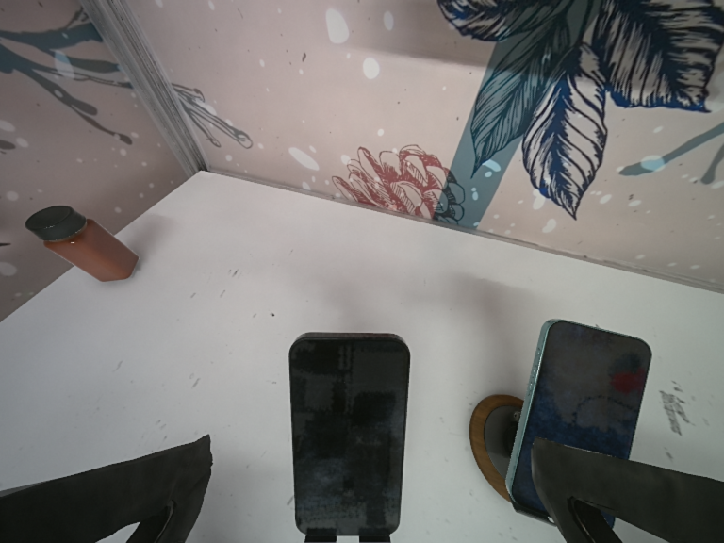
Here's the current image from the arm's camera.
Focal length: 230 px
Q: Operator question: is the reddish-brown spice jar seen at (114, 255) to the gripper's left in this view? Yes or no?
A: yes
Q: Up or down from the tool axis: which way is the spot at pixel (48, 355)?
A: You'd move down.
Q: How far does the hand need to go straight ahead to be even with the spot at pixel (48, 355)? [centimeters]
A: Something like 21.1 centimeters.
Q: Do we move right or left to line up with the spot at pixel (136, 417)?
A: left
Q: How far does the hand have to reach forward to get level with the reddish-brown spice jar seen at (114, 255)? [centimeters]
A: Roughly 23.9 centimeters.
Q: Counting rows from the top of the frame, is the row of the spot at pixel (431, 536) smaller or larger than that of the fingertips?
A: The row number is larger for the spot at pixel (431, 536).
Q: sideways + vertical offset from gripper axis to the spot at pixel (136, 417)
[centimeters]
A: You'd move 24.1 centimeters to the left and 7.6 centimeters down.
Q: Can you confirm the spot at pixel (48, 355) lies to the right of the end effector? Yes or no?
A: no
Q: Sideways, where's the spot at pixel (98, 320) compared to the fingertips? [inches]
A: About 13.7 inches to the left.
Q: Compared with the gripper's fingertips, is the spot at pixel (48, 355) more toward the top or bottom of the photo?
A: The spot at pixel (48, 355) is nearer the top of the photo than the gripper's fingertips.
